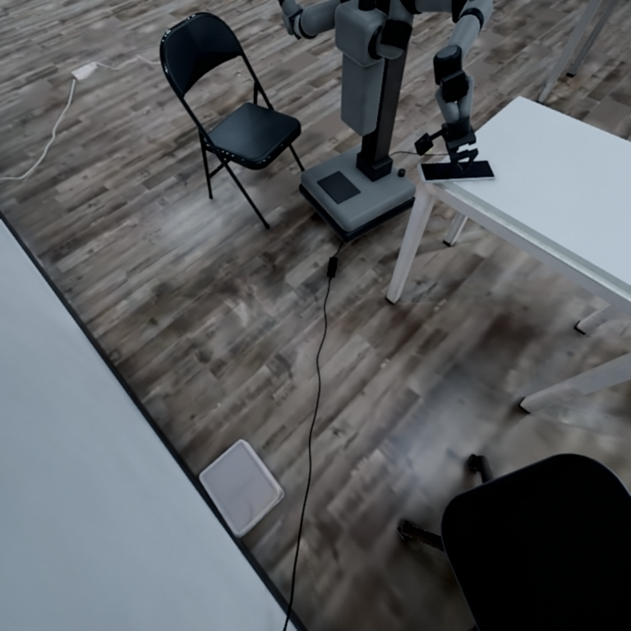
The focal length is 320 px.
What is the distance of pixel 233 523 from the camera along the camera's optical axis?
1.132 meters

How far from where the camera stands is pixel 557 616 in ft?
2.347

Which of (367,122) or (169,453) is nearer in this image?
(169,453)

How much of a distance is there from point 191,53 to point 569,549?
2.153m

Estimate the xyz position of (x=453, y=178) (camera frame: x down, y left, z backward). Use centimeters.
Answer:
(-39.5, -39.7, -92.7)

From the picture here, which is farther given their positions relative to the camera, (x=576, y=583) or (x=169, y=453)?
(x=169, y=453)

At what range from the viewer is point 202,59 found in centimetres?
145.2

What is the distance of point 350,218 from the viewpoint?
5.261ft

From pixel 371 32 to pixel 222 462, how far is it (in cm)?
160.1

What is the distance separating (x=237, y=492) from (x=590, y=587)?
101.4 cm

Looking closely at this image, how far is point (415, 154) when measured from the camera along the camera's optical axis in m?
2.103

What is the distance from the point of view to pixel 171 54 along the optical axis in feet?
4.412

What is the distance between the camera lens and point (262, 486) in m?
1.182

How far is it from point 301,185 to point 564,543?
181.1 cm

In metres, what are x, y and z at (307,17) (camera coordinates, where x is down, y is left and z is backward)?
(-1.075, 0.028, -1.159)

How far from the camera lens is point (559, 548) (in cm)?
76.7

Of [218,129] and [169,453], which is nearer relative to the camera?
[169,453]
